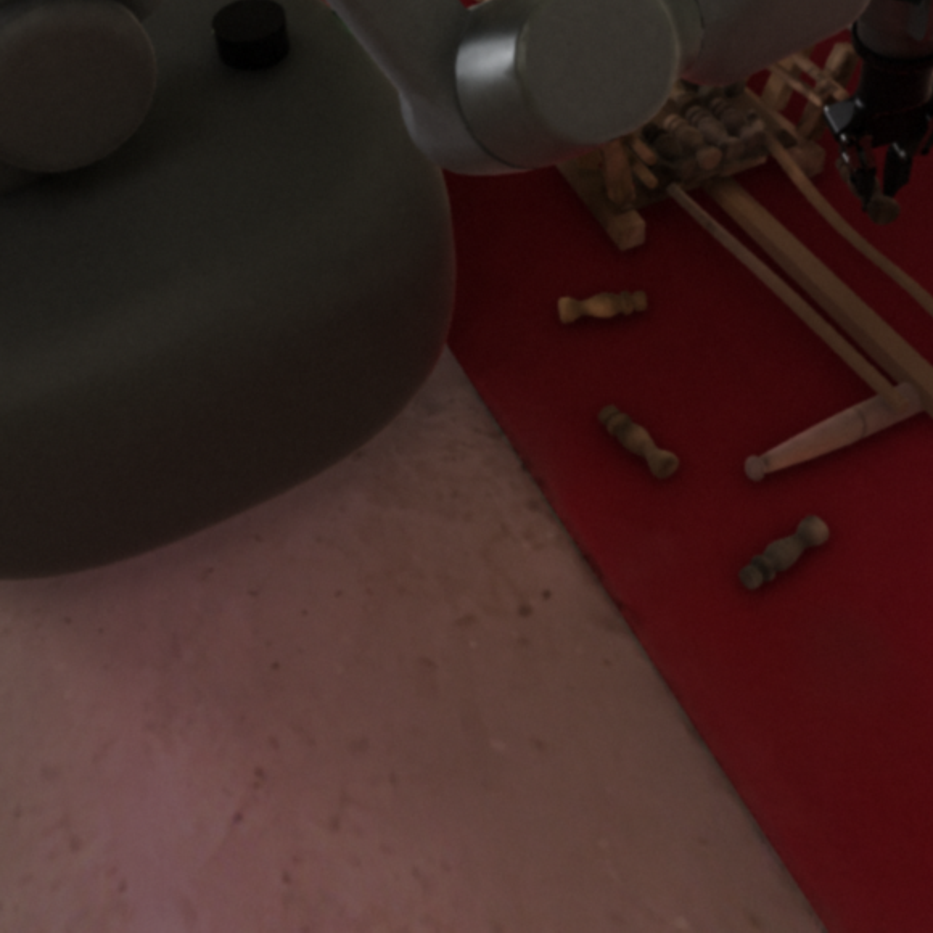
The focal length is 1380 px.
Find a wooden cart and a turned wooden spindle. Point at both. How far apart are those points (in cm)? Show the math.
Wooden cart: at (610, 201), depth: about 126.6 cm
Turned wooden spindle: at (623, 425), depth: about 110.9 cm
Gap in the image plane: about 19.5 cm
Depth gap = 126.6 - 110.9 = 15.7 cm
Distance = sqrt(gap in the image plane^2 + depth gap^2) = sqrt(19.5^2 + 15.7^2) = 25.0 cm
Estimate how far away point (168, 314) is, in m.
0.95
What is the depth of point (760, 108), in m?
1.30
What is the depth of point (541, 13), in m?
0.67
